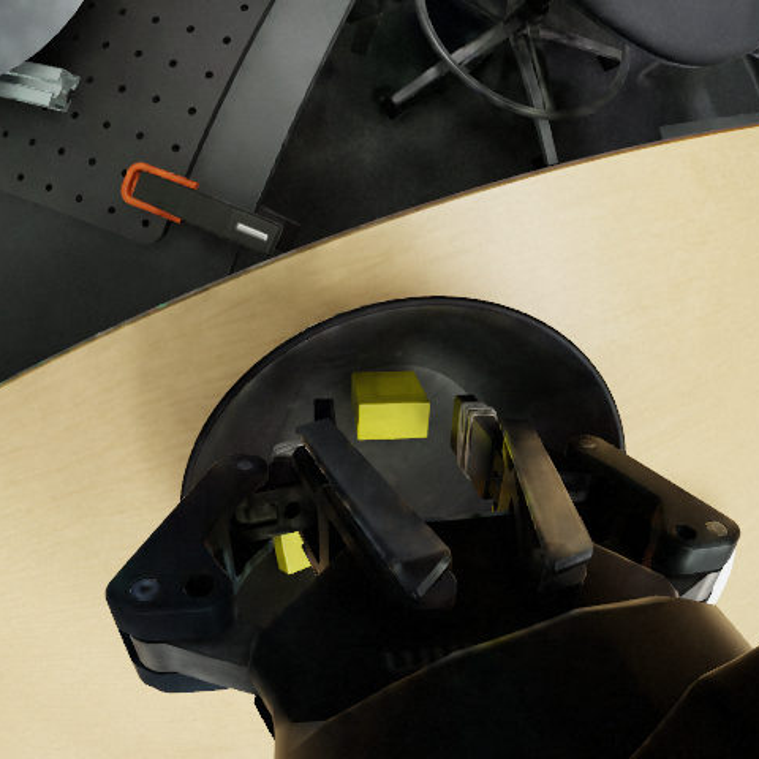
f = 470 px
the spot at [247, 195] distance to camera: 28.2 cm
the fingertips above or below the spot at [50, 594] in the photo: above
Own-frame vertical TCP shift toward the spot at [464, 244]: up
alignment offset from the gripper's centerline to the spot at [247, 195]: left: 6.9 cm, up: 8.7 cm
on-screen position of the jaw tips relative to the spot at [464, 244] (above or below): below
